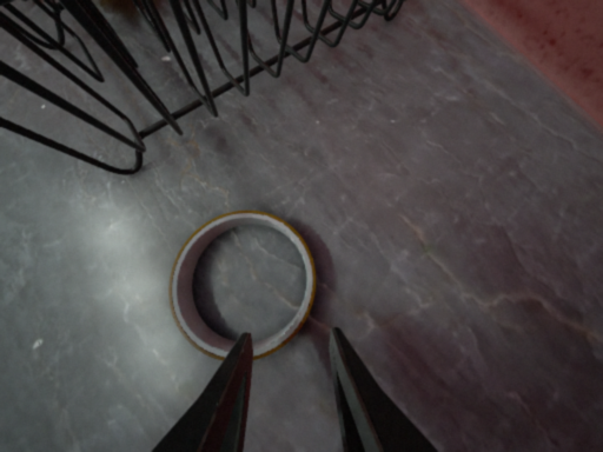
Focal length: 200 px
camera to the spot at (592, 219) distance pls
Around 5.8 inches

Between the black dish rack at (98, 31) and the spot at (338, 281), how far is it?
Around 5.8 inches

Nearer to camera: the spot at (291, 2), or the black dish rack at (98, 31)?
The black dish rack at (98, 31)

How far is the spot at (462, 343) from where the picture was taken?
Around 5.0 inches

The spot at (338, 281) is how far from the camera?
Around 5.4 inches

How far back from the lens is the spot at (313, 205)?
Around 5.9 inches

What's the depth to the spot at (101, 58)?
Around 7.1 inches

